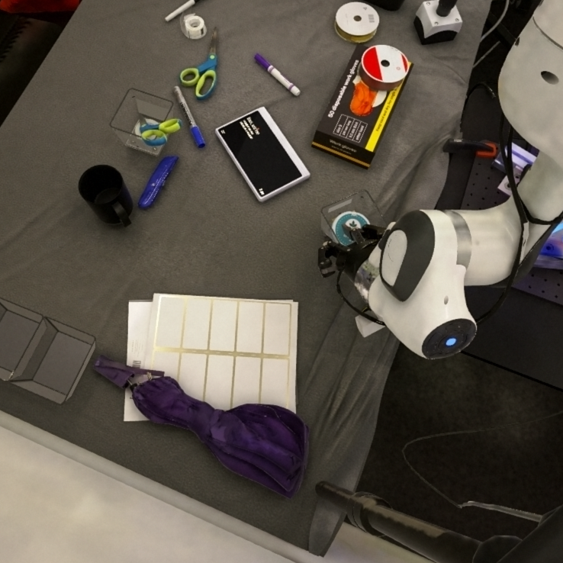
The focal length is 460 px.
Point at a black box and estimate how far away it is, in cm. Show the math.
Location: (361, 133)
Edges: (334, 93), (391, 117)
Size in the image = sqrt((391 - 334)^2 + (117 - 93)^2) = 62 px
Actual size ≈ 12.9 cm
Depth = focal length * actual size / size in the image = 460 * 12.9 / 62 = 95.7 cm
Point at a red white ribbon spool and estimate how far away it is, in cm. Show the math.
Location: (388, 78)
Edges: (371, 90), (393, 47)
Size in the image = sqrt((393 - 371)^2 + (90 - 47)^2) = 48 px
Actual size ≈ 10.2 cm
Depth = focal length * actual size / size in the image = 460 * 10.2 / 48 = 97.8 cm
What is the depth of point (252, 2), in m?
1.101
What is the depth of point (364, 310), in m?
0.754
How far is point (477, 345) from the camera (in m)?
0.862
